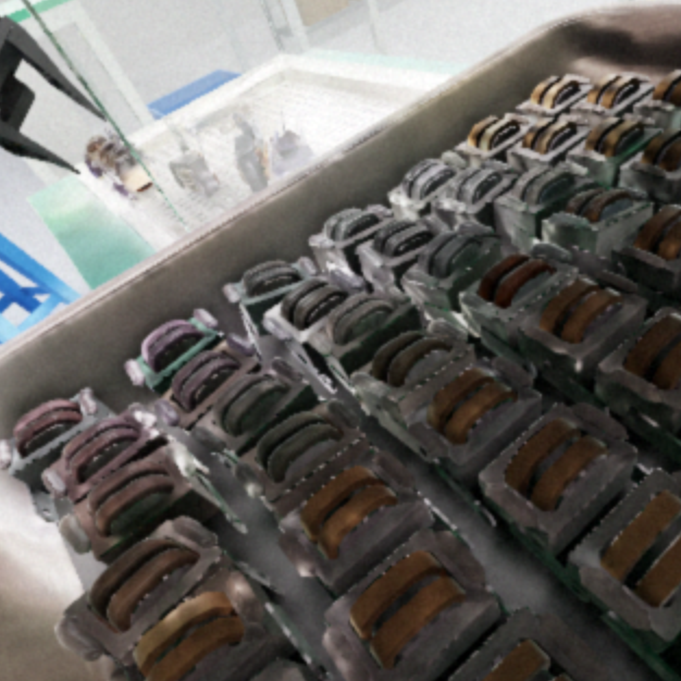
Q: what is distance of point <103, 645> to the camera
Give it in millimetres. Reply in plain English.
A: 133 mm.
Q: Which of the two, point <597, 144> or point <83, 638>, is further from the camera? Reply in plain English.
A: Point <597, 144>, it's more distant.
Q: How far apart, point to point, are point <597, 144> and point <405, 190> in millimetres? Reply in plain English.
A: Around 115 mm, point to point.
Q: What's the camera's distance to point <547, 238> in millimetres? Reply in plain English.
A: Roughly 227 mm.
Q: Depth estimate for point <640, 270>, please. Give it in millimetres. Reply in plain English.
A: Estimated at 182 mm.
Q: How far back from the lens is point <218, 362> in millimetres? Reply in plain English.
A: About 226 mm.
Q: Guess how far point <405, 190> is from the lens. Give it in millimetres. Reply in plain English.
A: The depth is 305 mm.
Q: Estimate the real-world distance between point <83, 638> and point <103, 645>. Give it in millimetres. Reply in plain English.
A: Just about 6 mm.
